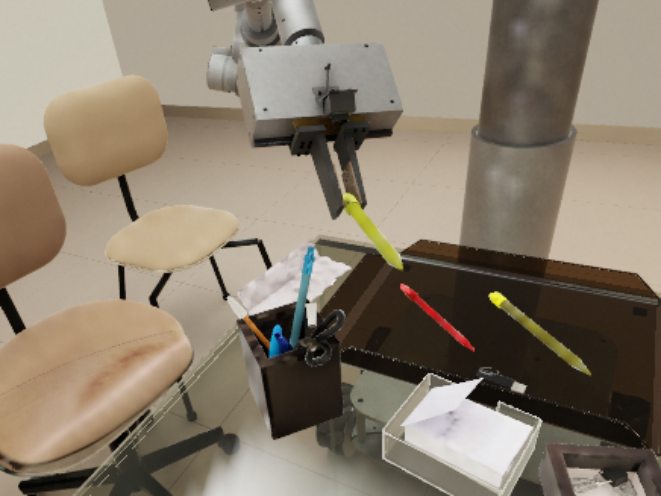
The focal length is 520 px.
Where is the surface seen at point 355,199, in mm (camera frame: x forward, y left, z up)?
(489, -17, 40)

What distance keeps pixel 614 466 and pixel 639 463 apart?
0.017 metres

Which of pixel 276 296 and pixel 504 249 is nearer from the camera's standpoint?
pixel 276 296

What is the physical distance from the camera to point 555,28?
0.780m

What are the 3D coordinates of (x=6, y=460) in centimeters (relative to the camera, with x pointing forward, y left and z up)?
(79.1, 56.1, -36.6)

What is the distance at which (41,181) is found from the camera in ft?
3.460

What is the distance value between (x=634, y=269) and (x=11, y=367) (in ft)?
6.730

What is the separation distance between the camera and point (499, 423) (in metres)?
0.473

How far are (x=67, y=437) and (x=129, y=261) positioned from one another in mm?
691

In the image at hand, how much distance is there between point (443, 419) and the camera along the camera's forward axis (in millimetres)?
479

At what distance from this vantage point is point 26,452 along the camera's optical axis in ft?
2.593

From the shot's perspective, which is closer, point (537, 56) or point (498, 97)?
point (537, 56)

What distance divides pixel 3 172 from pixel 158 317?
42.2 centimetres

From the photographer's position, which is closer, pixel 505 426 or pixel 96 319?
pixel 505 426

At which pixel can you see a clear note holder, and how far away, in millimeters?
(478, 489), 417 millimeters

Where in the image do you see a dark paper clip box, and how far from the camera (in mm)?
[561, 467], 420 mm

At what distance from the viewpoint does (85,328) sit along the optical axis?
101.7cm

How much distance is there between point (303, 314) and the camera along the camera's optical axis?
1.721 feet

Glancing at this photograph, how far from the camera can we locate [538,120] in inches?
33.11
